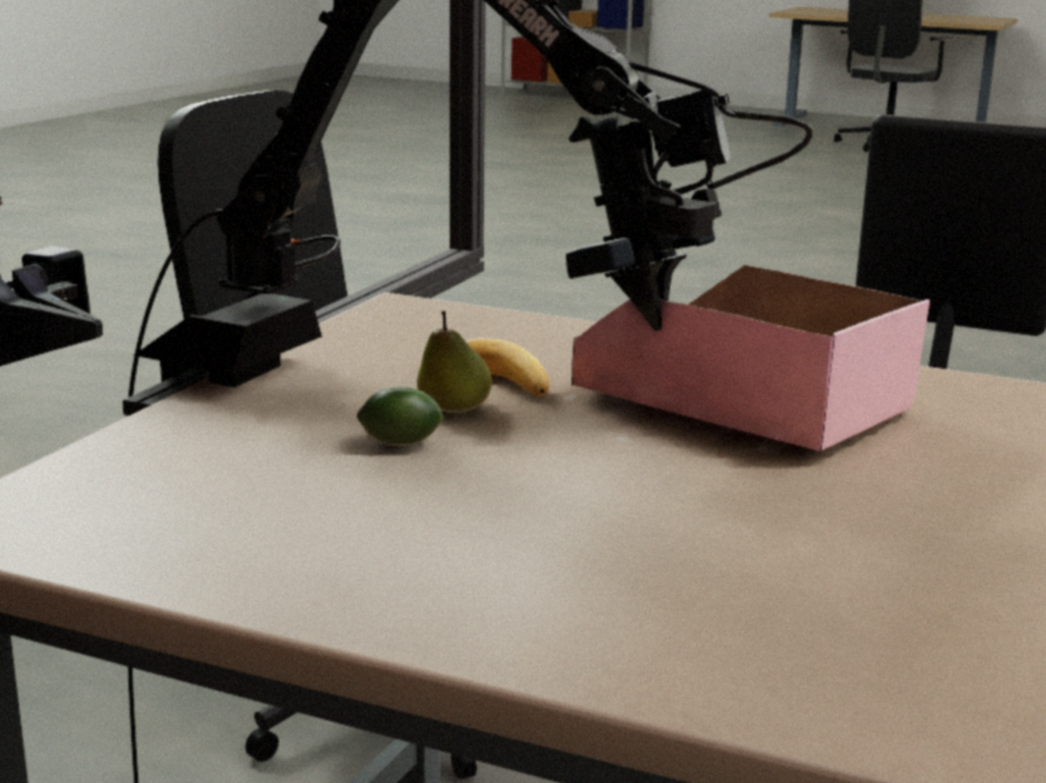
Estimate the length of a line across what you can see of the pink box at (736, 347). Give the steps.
Physical size: about 34.1 cm
Edge pixels: (597, 321), (917, 383)
Size in the image = sqrt((917 - 597)^2 + (383 - 321)^2) = 326 px
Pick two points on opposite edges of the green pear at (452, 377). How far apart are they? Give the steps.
Physical size: about 8.3 cm
Edge pixels: (426, 343), (476, 407)
Size in the image = sqrt((476 - 426)^2 + (407 - 343)^2) = 81 px
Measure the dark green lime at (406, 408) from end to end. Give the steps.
Physical size: about 6.5 cm
Edge pixels: (376, 439), (424, 392)
Size in the image = sqrt((424 - 376)^2 + (439 - 392)^2) = 67 px
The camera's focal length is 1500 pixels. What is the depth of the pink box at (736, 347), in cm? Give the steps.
Depth = focal length * physical size / size in the image = 1500 * 34.1 / 326 = 156.9 cm
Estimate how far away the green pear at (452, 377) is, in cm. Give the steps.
Depth = focal length * physical size / size in the image = 1500 * 8.3 / 81 = 153.7 cm
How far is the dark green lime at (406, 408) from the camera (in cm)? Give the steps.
Depth = focal length * physical size / size in the image = 1500 * 6.5 / 67 = 145.5 cm
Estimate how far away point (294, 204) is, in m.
1.555
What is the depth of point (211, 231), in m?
2.525
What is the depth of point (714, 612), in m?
1.143
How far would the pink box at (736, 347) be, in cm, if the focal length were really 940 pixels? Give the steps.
Depth = focal length * physical size / size in the image = 940 * 34.1 / 326 = 98.3 cm
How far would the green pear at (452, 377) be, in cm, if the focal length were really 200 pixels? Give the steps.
Depth = focal length * physical size / size in the image = 200 * 8.3 / 81 = 20.5 cm
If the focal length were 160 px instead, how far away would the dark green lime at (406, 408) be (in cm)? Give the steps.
Depth = focal length * physical size / size in the image = 160 * 6.5 / 67 = 15.5 cm
